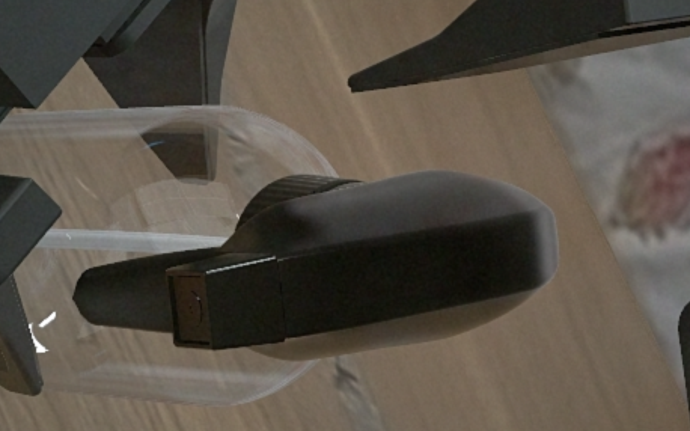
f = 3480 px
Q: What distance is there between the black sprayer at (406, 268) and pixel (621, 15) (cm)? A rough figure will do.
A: 8
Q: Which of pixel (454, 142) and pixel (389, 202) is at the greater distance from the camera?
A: pixel (454, 142)
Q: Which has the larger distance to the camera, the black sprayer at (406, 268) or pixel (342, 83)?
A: pixel (342, 83)
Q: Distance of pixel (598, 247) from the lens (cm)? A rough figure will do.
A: 127
